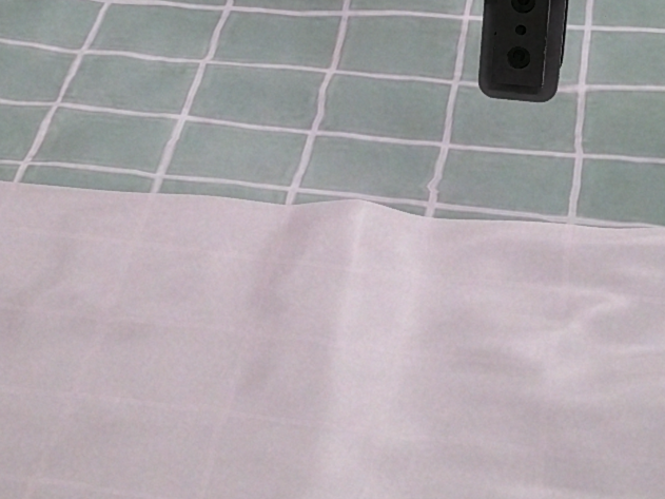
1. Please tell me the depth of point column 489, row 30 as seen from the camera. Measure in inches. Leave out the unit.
23.7
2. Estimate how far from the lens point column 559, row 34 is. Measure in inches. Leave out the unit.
23.6
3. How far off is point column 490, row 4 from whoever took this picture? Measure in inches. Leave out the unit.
23.6
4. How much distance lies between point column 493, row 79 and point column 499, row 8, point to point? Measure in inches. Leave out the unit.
0.8
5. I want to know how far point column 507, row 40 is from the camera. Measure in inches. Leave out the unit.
23.4
